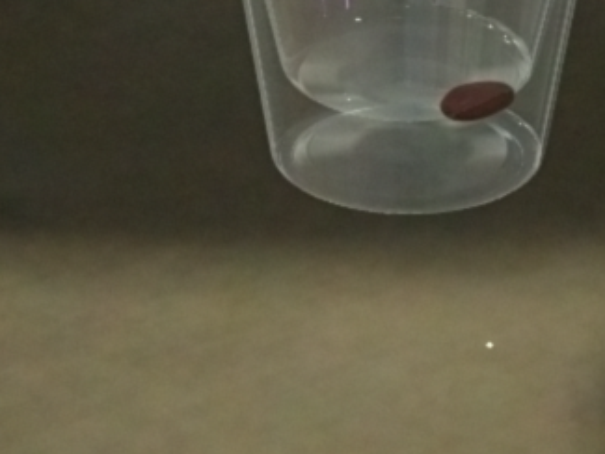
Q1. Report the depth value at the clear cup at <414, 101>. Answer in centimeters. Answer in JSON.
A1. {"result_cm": 79}

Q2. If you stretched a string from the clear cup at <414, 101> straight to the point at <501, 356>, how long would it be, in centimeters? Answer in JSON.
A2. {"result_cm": 5}

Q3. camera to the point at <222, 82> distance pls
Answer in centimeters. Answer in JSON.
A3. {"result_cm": 86}

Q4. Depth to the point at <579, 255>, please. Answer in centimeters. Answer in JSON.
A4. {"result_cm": 80}

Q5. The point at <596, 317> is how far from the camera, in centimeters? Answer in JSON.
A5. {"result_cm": 78}

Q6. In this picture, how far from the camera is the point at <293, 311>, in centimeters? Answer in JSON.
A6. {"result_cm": 78}

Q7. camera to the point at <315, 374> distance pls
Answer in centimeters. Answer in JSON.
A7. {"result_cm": 76}

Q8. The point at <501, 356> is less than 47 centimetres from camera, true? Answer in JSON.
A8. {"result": false}

